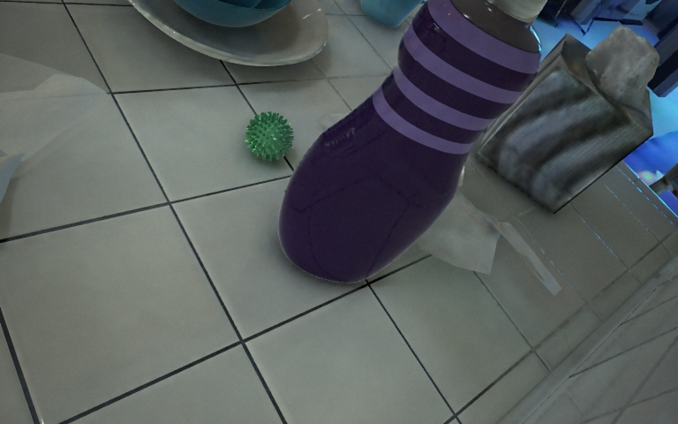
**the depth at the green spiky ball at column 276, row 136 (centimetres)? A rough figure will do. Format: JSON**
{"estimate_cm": 38}

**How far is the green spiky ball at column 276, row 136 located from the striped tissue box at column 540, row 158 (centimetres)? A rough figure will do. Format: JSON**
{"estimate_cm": 30}

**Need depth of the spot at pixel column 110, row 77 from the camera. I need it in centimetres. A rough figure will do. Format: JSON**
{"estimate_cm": 39}

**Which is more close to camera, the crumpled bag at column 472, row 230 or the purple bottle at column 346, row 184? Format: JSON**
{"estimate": "purple bottle"}

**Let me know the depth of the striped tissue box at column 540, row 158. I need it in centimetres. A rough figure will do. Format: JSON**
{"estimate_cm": 51}

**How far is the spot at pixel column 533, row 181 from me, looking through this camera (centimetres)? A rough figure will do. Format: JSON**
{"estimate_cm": 53}

